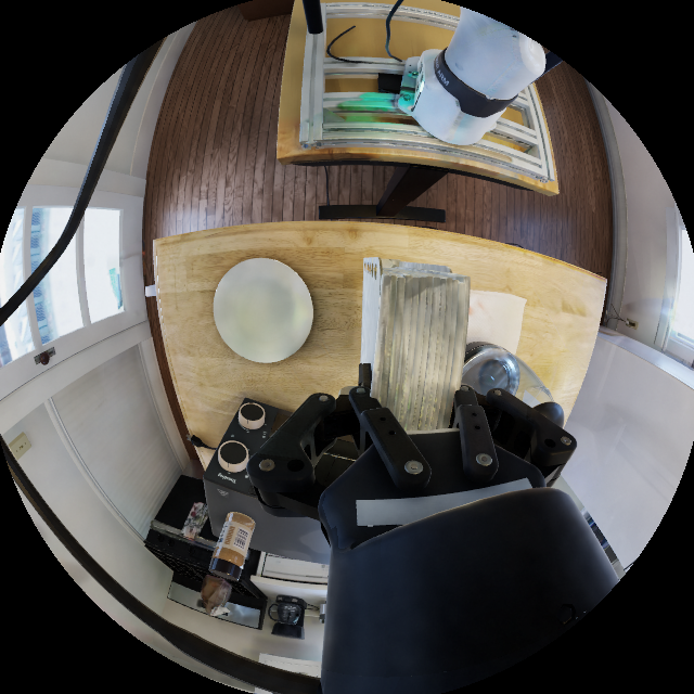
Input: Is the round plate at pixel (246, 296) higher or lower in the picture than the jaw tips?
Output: Higher
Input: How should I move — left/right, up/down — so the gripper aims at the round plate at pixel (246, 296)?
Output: 20.6 cm to the left, 2.3 cm up
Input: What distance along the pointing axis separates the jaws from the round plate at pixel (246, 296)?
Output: Roughly 22.4 cm
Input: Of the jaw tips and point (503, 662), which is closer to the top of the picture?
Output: The jaw tips
